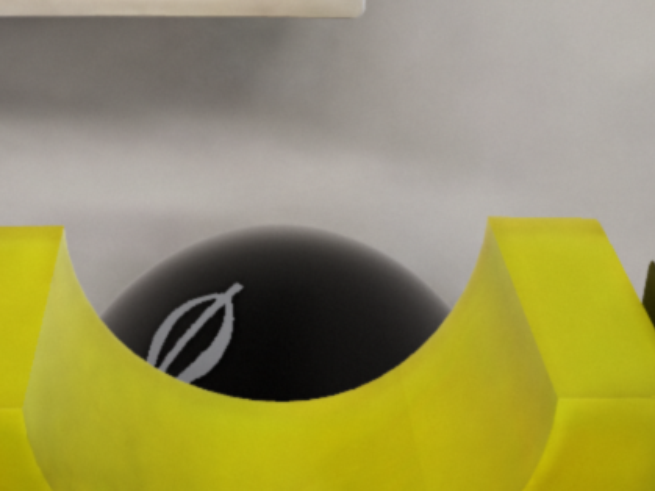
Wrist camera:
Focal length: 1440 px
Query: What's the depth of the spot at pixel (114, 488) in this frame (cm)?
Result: 12.0 cm
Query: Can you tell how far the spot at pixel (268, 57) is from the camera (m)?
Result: 0.285 m
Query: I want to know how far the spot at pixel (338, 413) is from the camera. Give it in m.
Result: 0.141 m
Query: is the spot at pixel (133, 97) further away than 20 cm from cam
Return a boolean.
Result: True
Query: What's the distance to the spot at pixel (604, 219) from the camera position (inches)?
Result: 11.9 in
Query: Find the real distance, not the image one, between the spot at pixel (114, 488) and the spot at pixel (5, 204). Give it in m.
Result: 0.186 m
